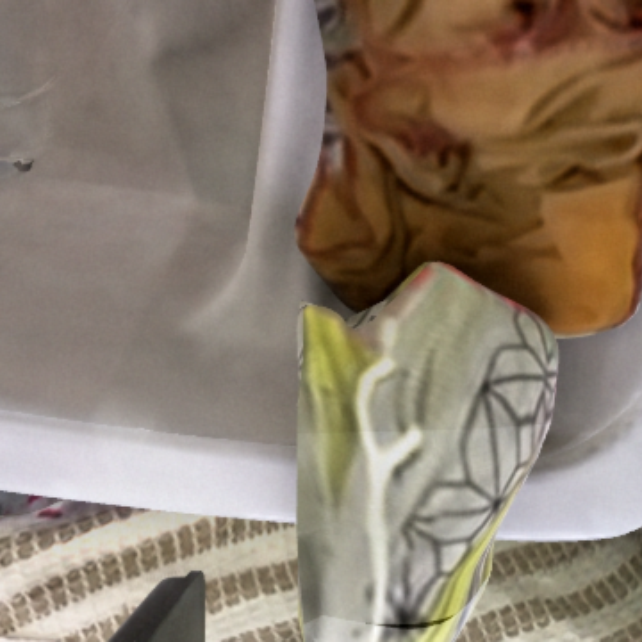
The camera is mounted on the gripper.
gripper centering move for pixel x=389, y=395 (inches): 0.5 left, 1.3 up
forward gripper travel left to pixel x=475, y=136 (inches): 2.3
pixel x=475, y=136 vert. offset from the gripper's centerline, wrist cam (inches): 4.1 up
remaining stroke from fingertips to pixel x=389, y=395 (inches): 2.2
